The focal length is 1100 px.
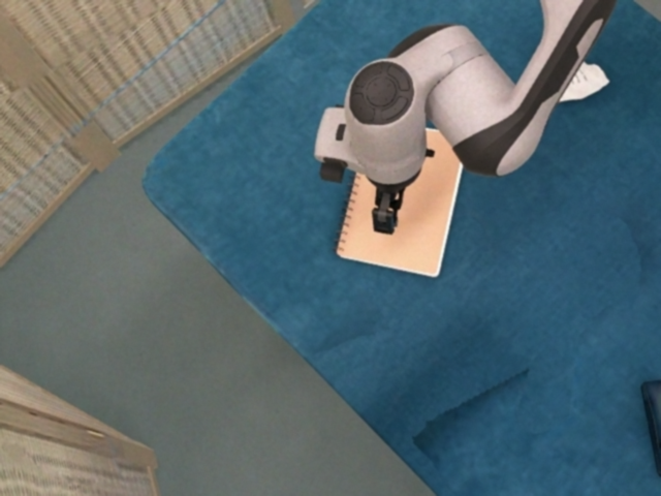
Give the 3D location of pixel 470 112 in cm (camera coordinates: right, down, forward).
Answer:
(14.9, -14.4, 116.8)

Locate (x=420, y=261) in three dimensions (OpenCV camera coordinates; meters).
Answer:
(0.124, 0.019, 1.503)

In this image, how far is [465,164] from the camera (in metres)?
1.193

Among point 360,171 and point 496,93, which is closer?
point 496,93

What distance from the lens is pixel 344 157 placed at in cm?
128.6

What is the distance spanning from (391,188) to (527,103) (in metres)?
0.257

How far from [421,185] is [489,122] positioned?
14.86 inches

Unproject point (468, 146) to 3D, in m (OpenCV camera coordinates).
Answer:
(0.147, -0.109, 1.174)

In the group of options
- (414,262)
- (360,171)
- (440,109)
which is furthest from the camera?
(414,262)

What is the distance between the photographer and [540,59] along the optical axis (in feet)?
3.626

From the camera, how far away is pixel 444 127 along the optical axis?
1197mm

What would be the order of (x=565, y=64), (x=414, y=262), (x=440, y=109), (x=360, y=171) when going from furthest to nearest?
(x=414, y=262), (x=360, y=171), (x=440, y=109), (x=565, y=64)

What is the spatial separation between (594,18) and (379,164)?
0.979ft

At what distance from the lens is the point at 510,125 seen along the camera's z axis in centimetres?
114.7

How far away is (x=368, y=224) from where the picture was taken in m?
1.525

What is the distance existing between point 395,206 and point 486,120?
0.871ft

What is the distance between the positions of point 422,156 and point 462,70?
0.454 ft

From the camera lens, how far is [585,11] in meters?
1.061

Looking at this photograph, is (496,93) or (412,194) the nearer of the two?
(496,93)

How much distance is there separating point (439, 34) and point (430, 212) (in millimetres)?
374

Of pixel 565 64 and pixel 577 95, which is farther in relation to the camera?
pixel 577 95

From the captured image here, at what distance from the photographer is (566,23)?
1074 mm

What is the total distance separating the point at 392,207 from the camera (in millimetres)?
1401
